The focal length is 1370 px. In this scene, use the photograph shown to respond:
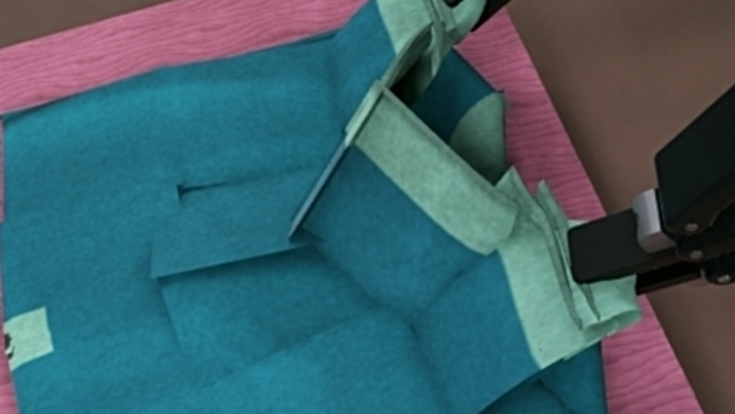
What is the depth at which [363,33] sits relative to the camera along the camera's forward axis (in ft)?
2.047

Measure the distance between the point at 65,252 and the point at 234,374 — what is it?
0.107 m

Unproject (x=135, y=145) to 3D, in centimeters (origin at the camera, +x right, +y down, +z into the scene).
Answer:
(-10.7, -2.8, 62.6)

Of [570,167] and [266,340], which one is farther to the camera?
[570,167]

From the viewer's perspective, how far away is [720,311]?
0.670 meters

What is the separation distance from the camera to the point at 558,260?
49.3 centimetres

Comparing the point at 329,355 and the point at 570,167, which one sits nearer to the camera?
the point at 329,355

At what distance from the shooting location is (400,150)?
0.529m

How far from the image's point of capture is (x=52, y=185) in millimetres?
624

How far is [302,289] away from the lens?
56.4 cm

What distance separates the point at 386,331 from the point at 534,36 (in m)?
0.301

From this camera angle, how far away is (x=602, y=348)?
0.553 meters

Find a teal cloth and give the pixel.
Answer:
(302, 216)

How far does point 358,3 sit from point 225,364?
0.731 feet

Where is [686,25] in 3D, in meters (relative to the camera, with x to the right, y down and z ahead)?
(0.179, -0.102, 0.787)

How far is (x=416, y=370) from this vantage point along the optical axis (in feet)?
1.759

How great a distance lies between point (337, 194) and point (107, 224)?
11.5cm
